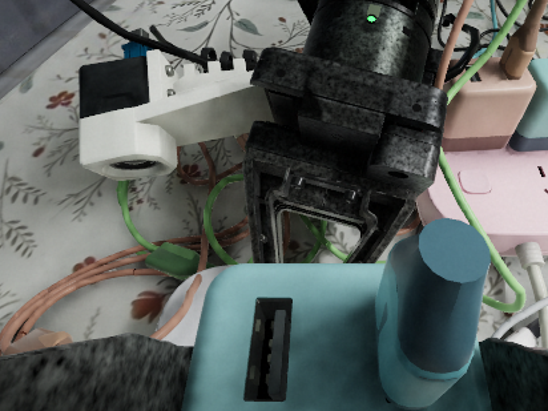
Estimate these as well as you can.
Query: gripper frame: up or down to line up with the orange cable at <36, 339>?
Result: down
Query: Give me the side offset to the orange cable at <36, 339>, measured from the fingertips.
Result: left 11.1 cm
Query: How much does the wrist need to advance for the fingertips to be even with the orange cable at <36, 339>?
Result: roughly 7.9 cm
